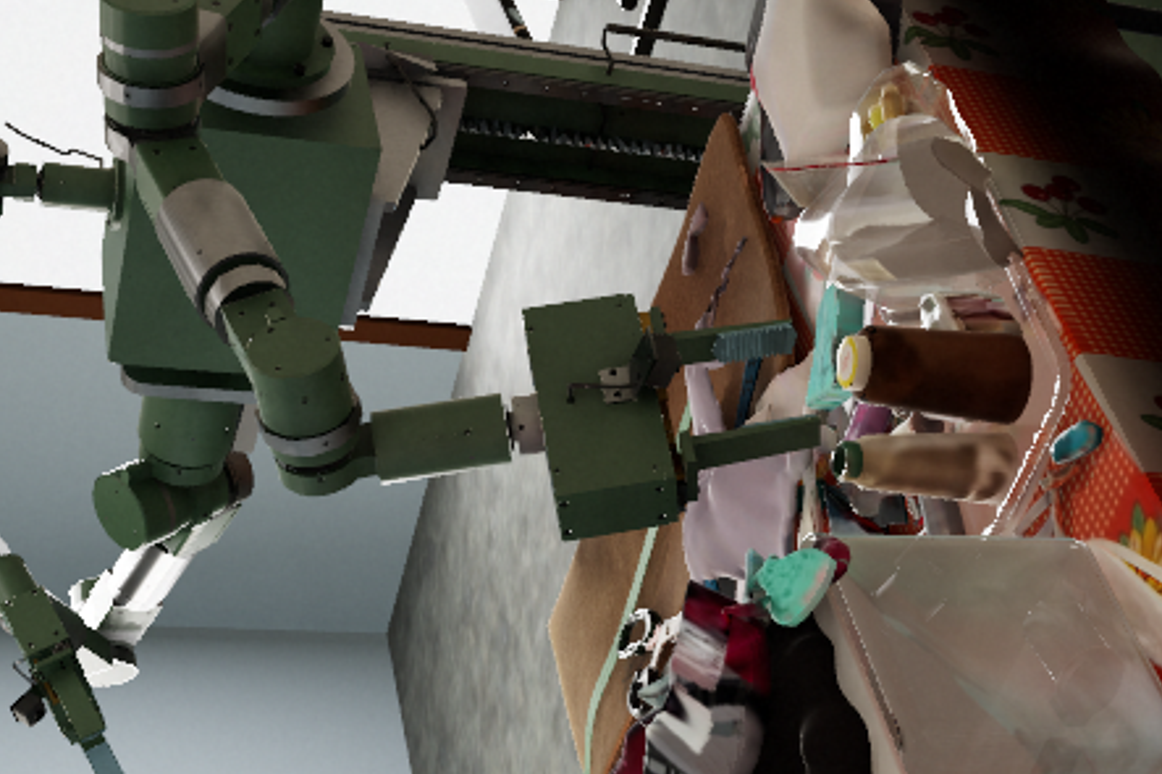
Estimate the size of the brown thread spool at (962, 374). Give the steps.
Physical size ≈ 12.0 cm
Opposite edges: (837, 362), (1030, 381)
Size in pixels = √((1030 − 837)² + (381 − 362)²) = 194 px
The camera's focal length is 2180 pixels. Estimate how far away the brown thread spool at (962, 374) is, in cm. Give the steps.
Distance from the camera = focal length × physical size / size in pixels = 2180 × 12.0 / 194 = 134.8 cm
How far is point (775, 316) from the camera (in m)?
1.68
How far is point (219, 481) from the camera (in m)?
2.22
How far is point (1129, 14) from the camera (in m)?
1.80
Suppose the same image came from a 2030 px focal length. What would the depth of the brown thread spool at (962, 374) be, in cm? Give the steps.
Distance from the camera = focal length × physical size / size in pixels = 2030 × 12.0 / 194 = 125.6 cm
